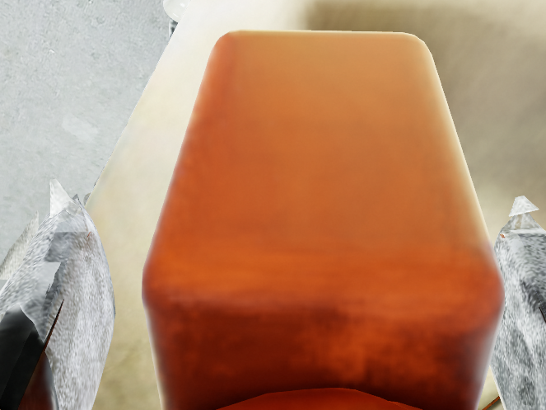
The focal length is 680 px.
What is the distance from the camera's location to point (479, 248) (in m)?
0.101

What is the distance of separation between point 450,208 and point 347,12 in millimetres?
112

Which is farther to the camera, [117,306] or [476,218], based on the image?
[117,306]

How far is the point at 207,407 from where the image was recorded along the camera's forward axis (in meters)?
0.111

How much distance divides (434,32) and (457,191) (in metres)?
0.105

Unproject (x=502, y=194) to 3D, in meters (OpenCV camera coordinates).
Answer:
(0.079, -0.004, 0.232)

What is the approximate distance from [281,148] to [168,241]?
0.100 ft

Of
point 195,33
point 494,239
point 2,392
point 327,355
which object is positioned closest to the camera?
point 2,392

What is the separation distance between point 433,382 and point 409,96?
0.061m

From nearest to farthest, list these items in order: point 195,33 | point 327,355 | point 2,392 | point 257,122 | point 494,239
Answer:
point 2,392, point 327,355, point 257,122, point 195,33, point 494,239

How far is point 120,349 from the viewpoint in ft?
0.998

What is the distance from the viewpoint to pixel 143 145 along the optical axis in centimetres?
24.1

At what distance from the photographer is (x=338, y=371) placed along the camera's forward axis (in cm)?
10.4

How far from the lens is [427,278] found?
9.6cm

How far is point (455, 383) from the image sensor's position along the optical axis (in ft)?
0.341

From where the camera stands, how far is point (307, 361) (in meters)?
0.103

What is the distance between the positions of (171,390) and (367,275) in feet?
0.127

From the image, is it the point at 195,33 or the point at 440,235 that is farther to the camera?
the point at 195,33

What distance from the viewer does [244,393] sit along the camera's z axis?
108mm

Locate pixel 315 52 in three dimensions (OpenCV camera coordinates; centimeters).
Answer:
(1.0, -3.5, 15.7)

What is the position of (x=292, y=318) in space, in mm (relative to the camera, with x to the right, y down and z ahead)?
(3, 16, 98)

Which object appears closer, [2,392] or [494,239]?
[2,392]
